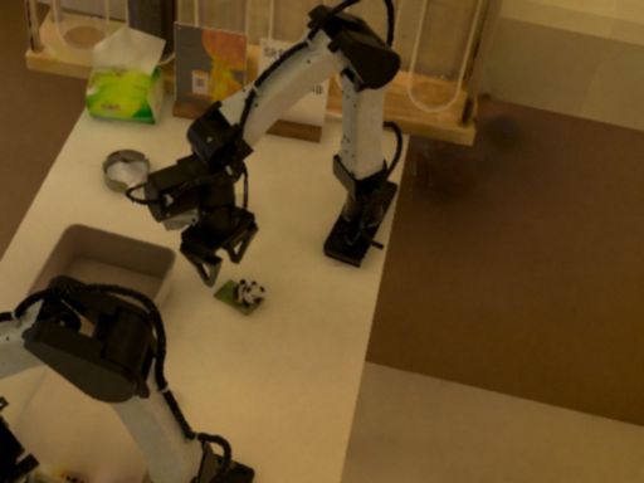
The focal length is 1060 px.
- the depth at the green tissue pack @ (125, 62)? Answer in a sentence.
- The green tissue pack @ (125, 62) sits 1.92 m from the camera.
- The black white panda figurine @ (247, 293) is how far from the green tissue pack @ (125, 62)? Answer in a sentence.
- The distance from the green tissue pack @ (125, 62) to the black white panda figurine @ (247, 293) is 0.54 m.
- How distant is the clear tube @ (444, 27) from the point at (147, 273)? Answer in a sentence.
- Going straight from the point at (147, 273) to the clear tube @ (444, 27) covers 0.66 m.
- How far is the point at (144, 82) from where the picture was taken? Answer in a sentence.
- The scene depth at the point at (144, 82) is 1.91 m.
